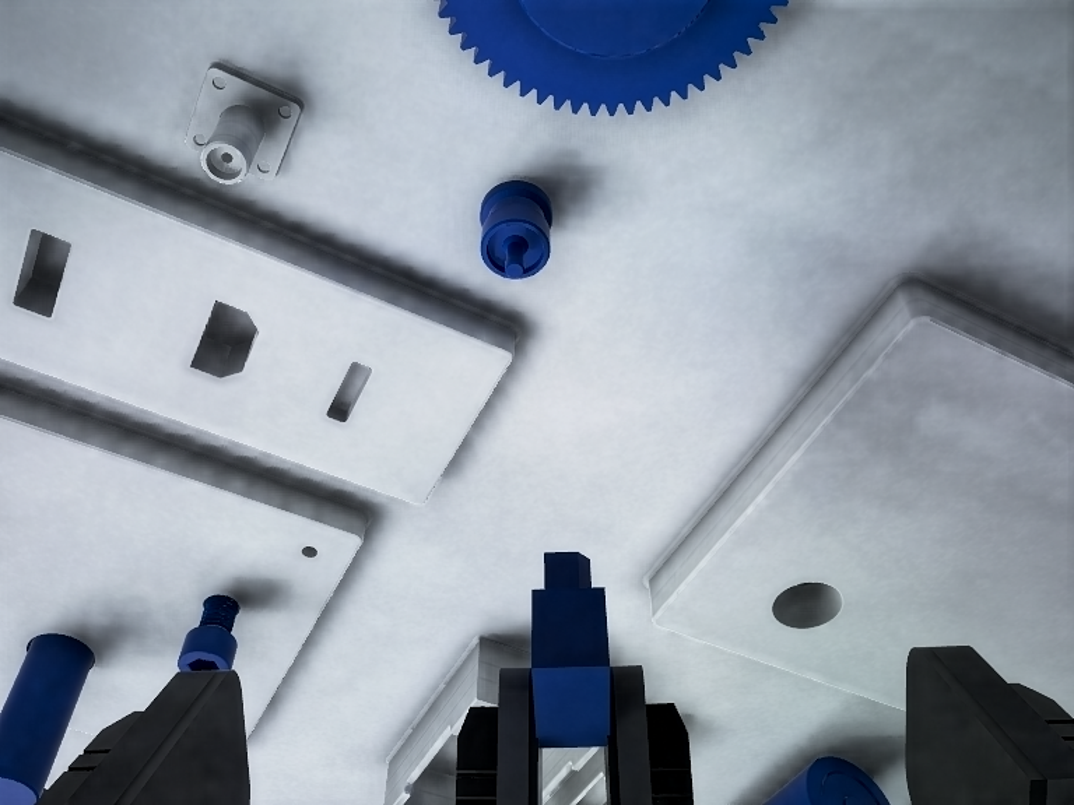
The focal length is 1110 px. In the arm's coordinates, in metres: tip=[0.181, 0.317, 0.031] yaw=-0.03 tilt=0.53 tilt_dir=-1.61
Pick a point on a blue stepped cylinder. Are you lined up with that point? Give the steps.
Blue stepped cylinder: at (508, 256)
Going straight down, the gripper lands at: (561, 287)
Error right in the image ≈ -0.009 m
Error up in the image ≈ 0.020 m
Image right, in the arm's axes = (cos(yaw), sin(yaw)) = (cos(-0.03), sin(-0.03)) = (1.000, -0.030)
Image up, in the arm's axes = (-sin(yaw), cos(yaw)) = (0.030, 1.000)
Move = error right × image right + error up × image up = -0.009 × (1.000, -0.030) + 0.020 × (0.030, 1.000) = (-0.008, 0.020) m
Target = tip + move = (0.181, 0.317) + (-0.008, 0.020) = (0.173, 0.337) m
Length of the move = √((-0.008)² + 0.020²) = 0.022 m
Lined up (within 0.02 m)? 0.022 ≥ 0.02, so no
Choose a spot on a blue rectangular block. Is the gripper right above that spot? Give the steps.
Blue rectangular block: at (571, 716)
Going straight down, the gripper lands at: (561, 287)
Error right in the image ≈ 0.000 m
Error up in the image ≈ -0.024 m
Image right, in the arm's axes = (cos(yaw), sin(yaw)) = (cos(-0.03), sin(-0.03)) = (1.000, -0.030)
Image up, in the arm's axes = (-sin(yaw), cos(yaw)) = (0.030, 1.000)
Move = error right × image right + error up × image up = 0.000 × (1.000, -0.030) + (-0.024) × (0.030, 1.000) = (-0.001, -0.024) m
Target = tip + move = (0.181, 0.317) + (-0.001, -0.024) = (0.180, 0.293) m
Length of the move = √((-0.001)² + (-0.024)²) = 0.024 m
Lined up (within 0.02 m)? 0.024 ≥ 0.02, so no
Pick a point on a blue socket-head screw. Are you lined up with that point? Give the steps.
Blue socket-head screw: at (216, 618)
Going straight down, the gripper lands at: (561, 287)
Error right in the image ≈ -0.087 m
Error up in the image ≈ -0.083 m
Image right, in the arm's axes = (cos(yaw), sin(yaw)) = (cos(-0.03), sin(-0.03)) = (1.000, -0.030)
Image up, in the arm's axes = (-sin(yaw), cos(yaw)) = (0.030, 1.000)
Move = error right × image right + error up × image up = -0.087 × (1.000, -0.030) + (-0.083) × (0.030, 1.000) = (-0.089, -0.080) m
Target = tip + move = (0.181, 0.317) + (-0.089, -0.080) = (0.092, 0.237) m
Length of the move = √((-0.089)² + (-0.080)²) = 0.120 m
Lined up (within 0.02 m)? 0.120 ≥ 0.02, so no
